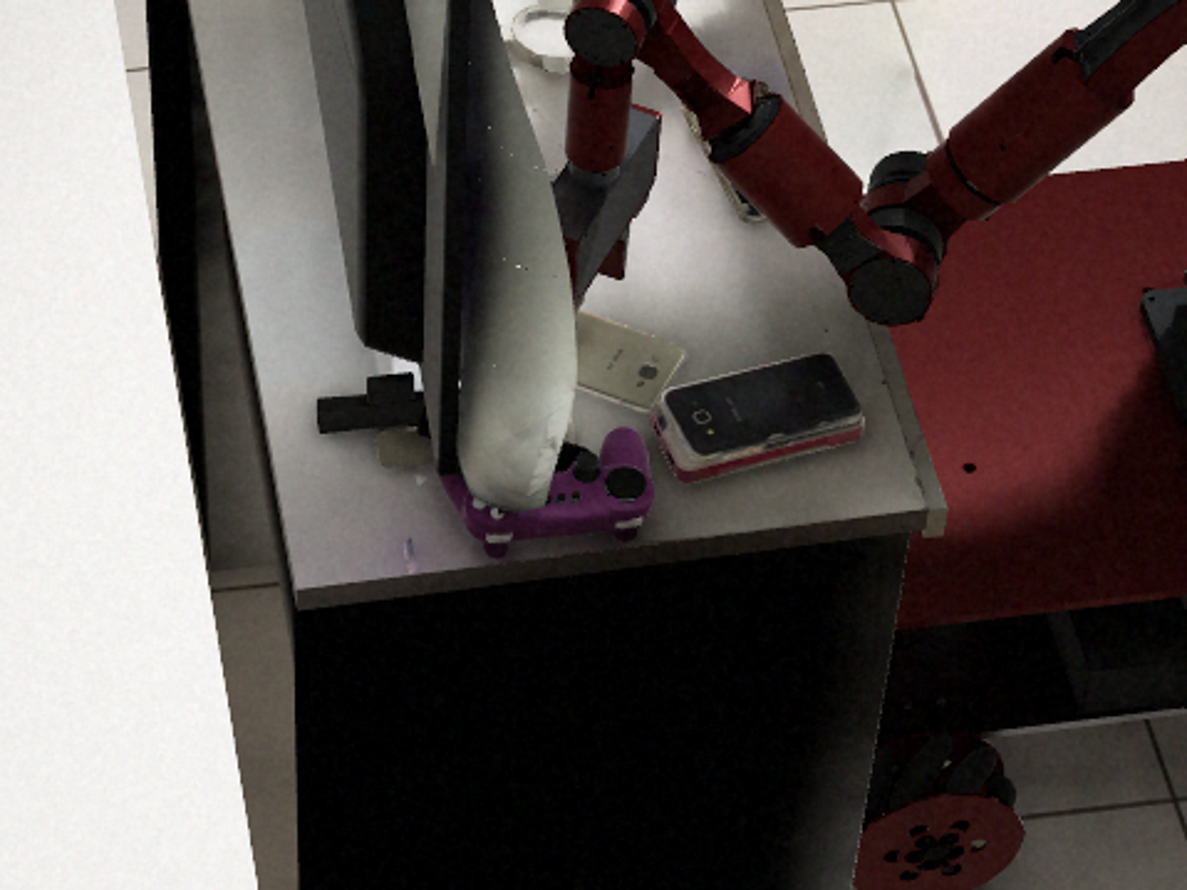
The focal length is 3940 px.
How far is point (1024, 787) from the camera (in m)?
3.827
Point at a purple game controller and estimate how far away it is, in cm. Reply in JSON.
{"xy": [571, 504], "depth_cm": 293.9}
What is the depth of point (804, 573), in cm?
303.4
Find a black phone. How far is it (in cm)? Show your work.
Position in the image: (757, 400)
Edges: (672, 427), (849, 384)
Size in pixels = √((849 - 672)² + (427 - 384)²) = 182 px
Physical size ≈ 14.5 cm
Distance = focal length × physical size / size in pixels = 3940 × 14.5 / 182 = 313.9 cm
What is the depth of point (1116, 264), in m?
3.835
